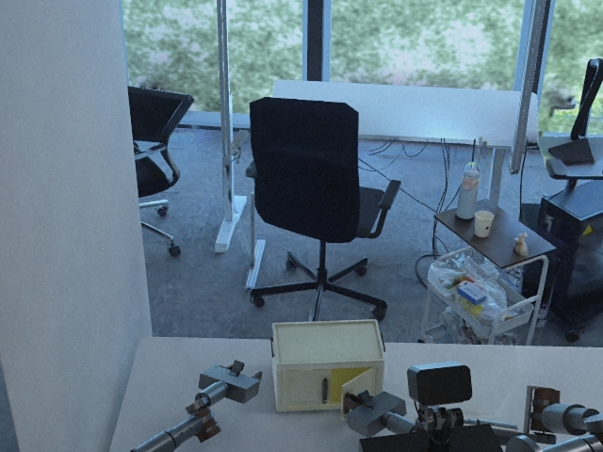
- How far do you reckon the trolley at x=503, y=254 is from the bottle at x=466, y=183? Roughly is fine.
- 1ft
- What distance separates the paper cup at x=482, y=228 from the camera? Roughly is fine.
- 12ft
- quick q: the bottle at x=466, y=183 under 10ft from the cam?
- no
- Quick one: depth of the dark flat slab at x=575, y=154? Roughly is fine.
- 12ft
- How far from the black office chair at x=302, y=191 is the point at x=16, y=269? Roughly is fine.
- 7ft
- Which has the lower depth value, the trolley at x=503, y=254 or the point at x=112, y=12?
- the point at x=112, y=12
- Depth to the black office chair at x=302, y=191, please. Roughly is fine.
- 13ft
